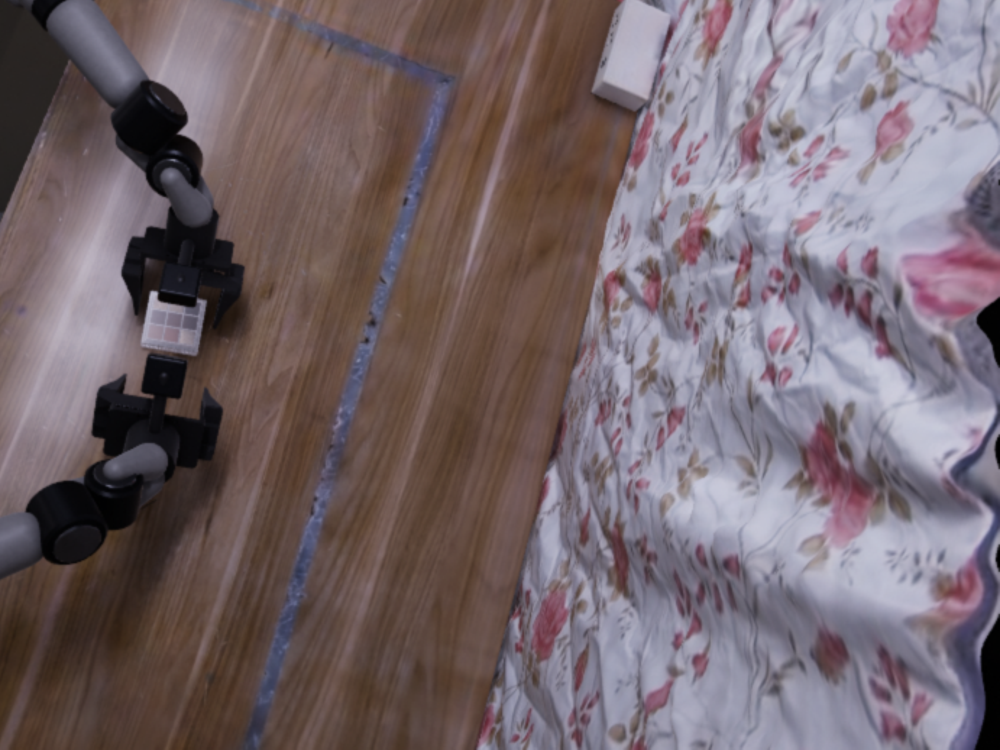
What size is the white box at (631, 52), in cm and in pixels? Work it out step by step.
Real span: about 14.6 cm
Edges: (617, 103), (646, 4)
Span in the image = sqrt((646 - 617)^2 + (103 - 4)^2) = 103 px
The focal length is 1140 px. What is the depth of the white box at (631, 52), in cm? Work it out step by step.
Distance = focal length * real span / span in the image = 1140 * 14.6 / 103 = 161.6 cm
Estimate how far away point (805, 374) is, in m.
0.860
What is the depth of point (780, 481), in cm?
89.3
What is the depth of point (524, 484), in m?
1.463
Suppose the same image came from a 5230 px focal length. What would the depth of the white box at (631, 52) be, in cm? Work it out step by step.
Distance = focal length * real span / span in the image = 5230 * 14.6 / 103 = 741.3 cm
